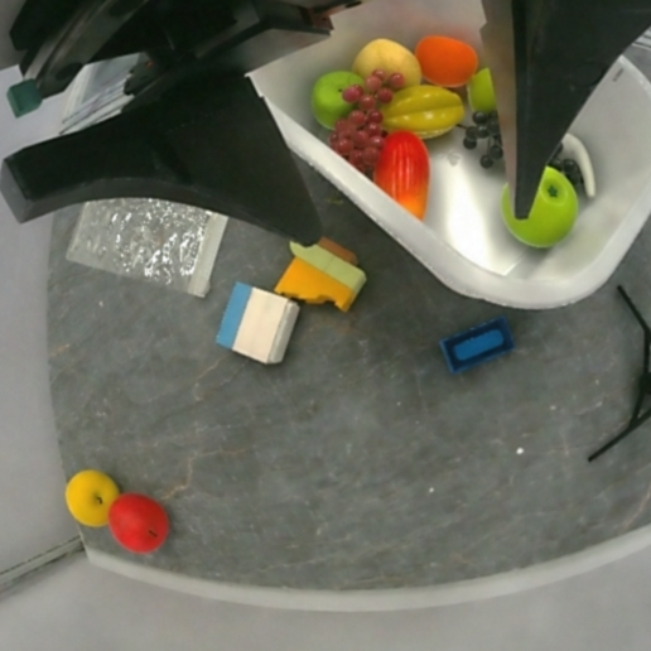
Q1. Is the red grapes located at [358, 139] or is the point at [273, 370] the farther one from the camera?
A1. The point at [273, 370].

Q2. What's the depth to the orange located at [449, 68]? No need to be exact.
A2. Approx. 11 inches.

Q3. Tell me how far into the scene the yellow apple located at [92, 493] sits, measured from the camera. No need to be exact.
A3. Approx. 13 inches.

Q4. Tell me how far into the scene the point at [159, 379] sits, measured from the camera. No need to be exact.
A4. Approx. 15 inches.

